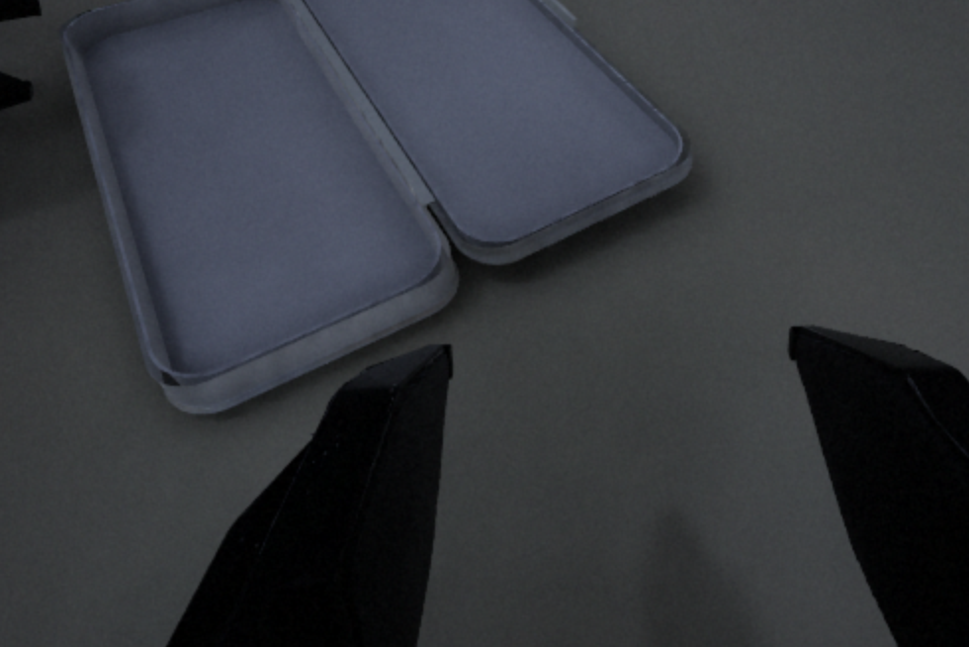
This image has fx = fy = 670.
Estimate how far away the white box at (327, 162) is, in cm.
23.0
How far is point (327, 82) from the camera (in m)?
0.27
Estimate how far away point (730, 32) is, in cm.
30.4
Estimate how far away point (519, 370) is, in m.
0.20
